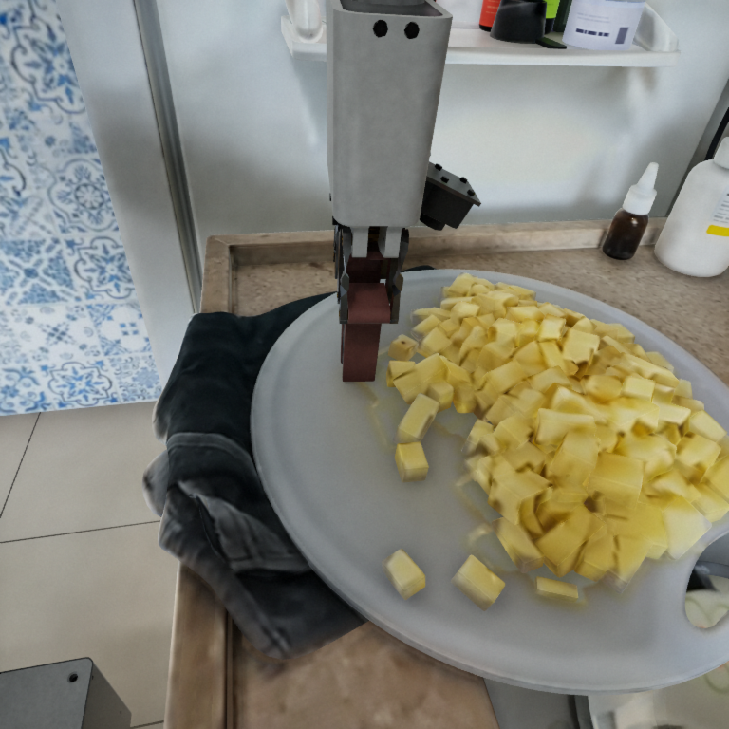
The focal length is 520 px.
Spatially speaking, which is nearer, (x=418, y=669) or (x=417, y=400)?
(x=418, y=669)

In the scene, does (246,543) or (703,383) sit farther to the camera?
(703,383)

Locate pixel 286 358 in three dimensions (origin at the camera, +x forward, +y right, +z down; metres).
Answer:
(0.355, -0.053, -0.004)

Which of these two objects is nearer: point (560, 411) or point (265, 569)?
point (265, 569)

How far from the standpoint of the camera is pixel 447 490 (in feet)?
0.929

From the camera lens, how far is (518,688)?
0.350 meters

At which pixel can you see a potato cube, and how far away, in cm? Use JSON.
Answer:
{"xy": [403, 574], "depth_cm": 23.6}

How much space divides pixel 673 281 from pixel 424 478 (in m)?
0.355

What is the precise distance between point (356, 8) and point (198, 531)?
22.1cm

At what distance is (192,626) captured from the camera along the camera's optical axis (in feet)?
0.707

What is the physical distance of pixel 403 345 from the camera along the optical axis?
356 mm

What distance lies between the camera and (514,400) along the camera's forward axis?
30.5 cm

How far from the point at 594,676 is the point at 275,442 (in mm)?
189

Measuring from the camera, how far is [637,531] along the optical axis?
0.849 feet

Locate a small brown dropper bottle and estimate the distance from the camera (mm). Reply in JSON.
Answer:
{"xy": [618, 234], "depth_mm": 495}

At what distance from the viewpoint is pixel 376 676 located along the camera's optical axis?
222mm

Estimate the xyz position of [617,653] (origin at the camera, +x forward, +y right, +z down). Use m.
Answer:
(0.226, 0.109, 0.125)

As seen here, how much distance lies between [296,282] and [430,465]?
0.732 feet

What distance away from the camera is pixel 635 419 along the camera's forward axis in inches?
11.13

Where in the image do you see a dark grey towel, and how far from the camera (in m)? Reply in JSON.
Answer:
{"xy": [200, 478], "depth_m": 0.256}
